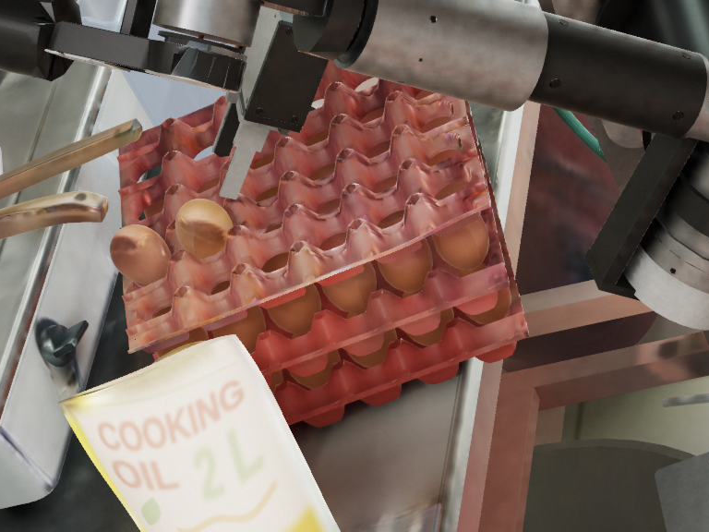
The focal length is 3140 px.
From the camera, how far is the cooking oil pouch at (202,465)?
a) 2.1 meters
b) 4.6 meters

a

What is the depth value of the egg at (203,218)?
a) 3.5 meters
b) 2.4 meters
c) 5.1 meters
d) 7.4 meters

b

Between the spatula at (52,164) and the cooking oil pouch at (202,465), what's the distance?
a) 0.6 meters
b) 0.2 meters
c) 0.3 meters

c

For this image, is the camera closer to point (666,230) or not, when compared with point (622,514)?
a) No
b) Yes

b

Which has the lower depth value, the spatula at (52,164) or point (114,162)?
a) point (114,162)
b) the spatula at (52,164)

b

